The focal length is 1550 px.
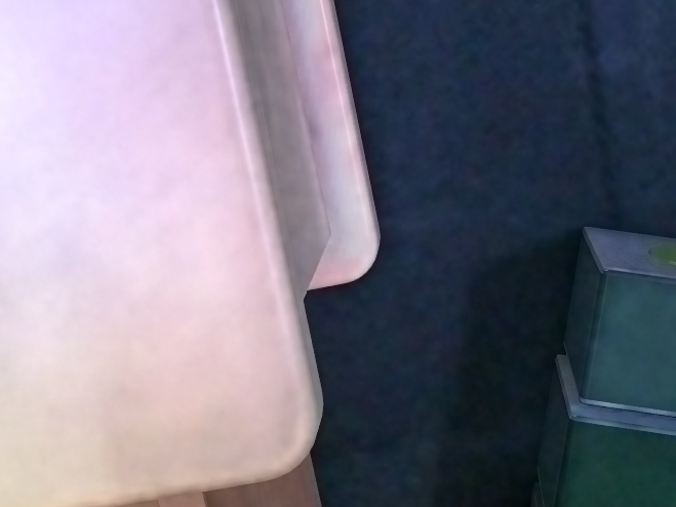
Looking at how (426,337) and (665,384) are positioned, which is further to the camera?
(426,337)

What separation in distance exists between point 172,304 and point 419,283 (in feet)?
0.373

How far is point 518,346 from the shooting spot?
0.268 metres

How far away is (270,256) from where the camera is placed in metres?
0.156

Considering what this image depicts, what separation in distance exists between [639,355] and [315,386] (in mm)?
82

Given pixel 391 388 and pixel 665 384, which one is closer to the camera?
pixel 665 384

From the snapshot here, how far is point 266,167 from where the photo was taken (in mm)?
156

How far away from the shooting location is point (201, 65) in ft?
0.501

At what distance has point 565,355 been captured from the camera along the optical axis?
0.267m

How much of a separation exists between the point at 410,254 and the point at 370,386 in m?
0.025

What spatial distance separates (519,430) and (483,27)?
0.230 ft

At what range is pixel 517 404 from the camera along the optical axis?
27.0 centimetres

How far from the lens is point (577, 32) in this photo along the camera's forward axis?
25.7 cm

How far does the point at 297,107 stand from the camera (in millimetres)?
242

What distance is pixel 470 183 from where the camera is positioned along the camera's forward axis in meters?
0.263

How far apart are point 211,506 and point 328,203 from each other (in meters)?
0.085

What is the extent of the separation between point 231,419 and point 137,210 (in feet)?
0.077

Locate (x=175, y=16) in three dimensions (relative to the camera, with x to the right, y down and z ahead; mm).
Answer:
(-16, -23, 152)

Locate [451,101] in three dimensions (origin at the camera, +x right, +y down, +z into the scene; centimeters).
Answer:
(1.9, -2.6, 26.1)

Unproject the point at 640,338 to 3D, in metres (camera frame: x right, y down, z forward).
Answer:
(0.045, 0.012, 0.229)
